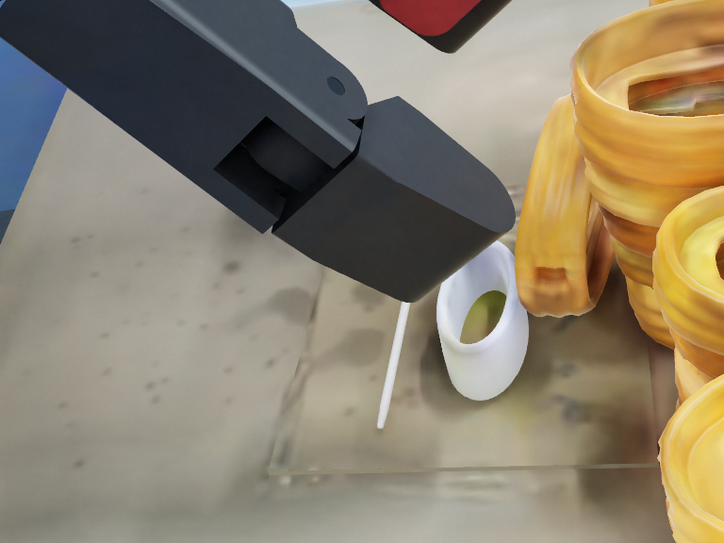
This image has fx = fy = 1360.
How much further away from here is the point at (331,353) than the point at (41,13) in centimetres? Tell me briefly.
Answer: 14.0 cm.
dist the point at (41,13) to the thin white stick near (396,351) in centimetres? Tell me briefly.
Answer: Roughly 18.1 cm.
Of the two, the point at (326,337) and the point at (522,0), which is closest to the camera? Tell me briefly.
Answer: The point at (326,337) is in front.
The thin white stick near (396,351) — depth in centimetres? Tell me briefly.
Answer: Roughly 46.0 cm from the viewpoint.
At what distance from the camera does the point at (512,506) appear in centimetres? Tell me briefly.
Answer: Around 40.9 cm.
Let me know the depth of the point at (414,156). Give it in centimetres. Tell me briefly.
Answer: The point at (414,156) sits about 36.2 cm away.
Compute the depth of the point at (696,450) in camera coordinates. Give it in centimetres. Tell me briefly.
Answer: Roughly 32.3 cm.
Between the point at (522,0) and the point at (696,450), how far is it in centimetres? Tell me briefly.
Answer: Around 33.8 cm.
